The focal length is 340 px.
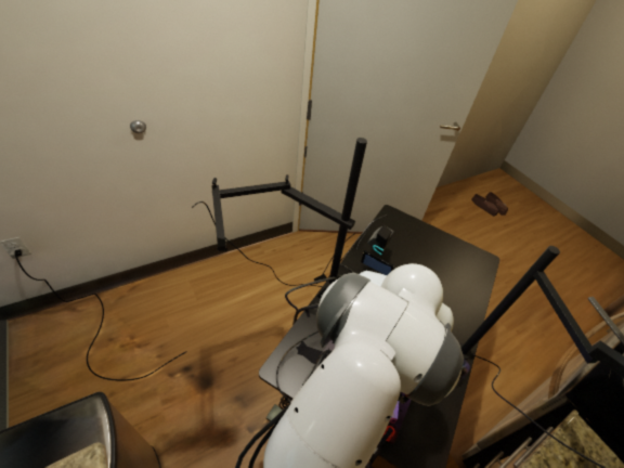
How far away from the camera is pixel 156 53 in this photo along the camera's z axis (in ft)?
4.53

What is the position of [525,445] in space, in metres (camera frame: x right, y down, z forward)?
(0.685, 0.677, 1.008)

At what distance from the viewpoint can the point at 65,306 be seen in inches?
78.11

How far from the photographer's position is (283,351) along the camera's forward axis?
1107 mm

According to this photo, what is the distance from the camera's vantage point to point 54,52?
4.123 feet

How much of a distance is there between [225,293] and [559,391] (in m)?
1.71

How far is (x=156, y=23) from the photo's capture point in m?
1.31

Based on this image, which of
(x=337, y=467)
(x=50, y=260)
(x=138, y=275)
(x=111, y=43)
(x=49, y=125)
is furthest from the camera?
(x=138, y=275)

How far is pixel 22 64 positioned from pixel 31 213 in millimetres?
635

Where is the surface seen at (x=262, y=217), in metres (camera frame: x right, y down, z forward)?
(-0.304, -0.108, 2.257)

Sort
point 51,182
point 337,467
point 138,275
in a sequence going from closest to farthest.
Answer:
point 337,467
point 51,182
point 138,275

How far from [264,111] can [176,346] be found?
4.240 feet

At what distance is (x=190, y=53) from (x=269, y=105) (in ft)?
1.38

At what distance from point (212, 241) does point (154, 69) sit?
1.04 meters

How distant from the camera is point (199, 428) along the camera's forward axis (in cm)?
160.2

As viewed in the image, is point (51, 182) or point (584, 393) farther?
point (51, 182)

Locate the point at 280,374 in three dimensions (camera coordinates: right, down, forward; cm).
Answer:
(-9.1, 42.9, 105.6)

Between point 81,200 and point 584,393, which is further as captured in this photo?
point 81,200

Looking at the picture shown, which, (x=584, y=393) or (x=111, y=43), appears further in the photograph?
(x=111, y=43)

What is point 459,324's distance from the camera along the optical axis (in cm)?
121.9

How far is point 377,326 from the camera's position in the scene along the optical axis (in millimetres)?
432

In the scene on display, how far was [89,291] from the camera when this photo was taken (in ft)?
6.65

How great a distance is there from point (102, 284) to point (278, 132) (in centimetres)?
128.6
